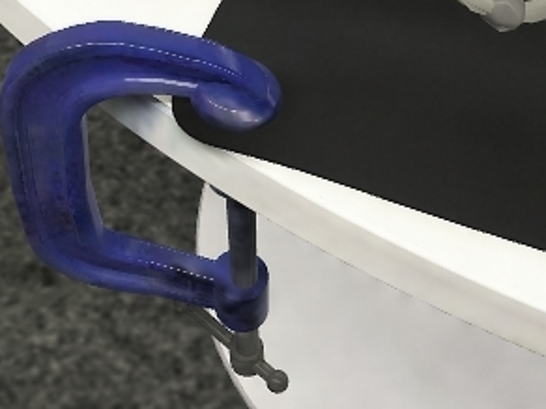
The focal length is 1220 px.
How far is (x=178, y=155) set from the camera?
0.427 m

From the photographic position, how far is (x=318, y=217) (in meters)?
0.401

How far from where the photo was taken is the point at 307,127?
16.19 inches

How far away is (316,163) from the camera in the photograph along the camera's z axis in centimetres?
40.2

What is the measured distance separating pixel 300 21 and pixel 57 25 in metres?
0.088

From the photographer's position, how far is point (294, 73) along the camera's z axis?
16.78 inches

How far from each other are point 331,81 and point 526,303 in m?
0.103

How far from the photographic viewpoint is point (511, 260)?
387 mm

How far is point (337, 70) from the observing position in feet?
1.407

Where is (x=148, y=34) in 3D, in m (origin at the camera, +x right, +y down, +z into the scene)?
(-0.041, -0.055, 0.396)

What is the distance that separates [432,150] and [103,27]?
0.116 meters

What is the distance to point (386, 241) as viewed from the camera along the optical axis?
0.391 meters

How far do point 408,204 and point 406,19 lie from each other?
86mm

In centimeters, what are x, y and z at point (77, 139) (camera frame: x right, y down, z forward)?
(-6.9, -2.3, 42.9)
